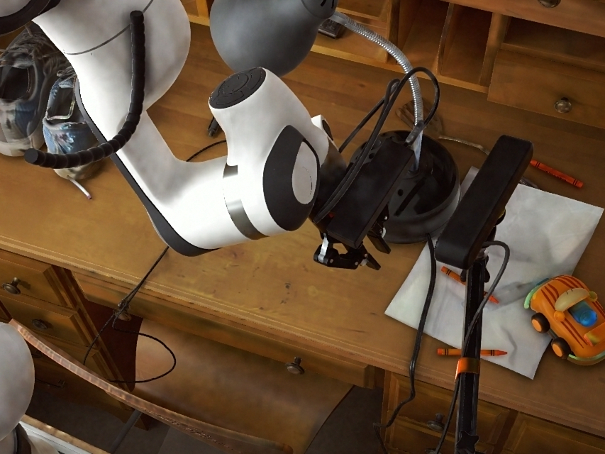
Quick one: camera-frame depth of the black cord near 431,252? It's roughly 1.23 m from the lens.
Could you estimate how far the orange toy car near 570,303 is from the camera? It's about 1.13 m away.
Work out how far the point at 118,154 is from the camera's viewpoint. It's about 0.89 m away.
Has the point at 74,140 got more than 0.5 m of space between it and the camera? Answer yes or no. yes
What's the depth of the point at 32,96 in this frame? Close to 1.35 m.
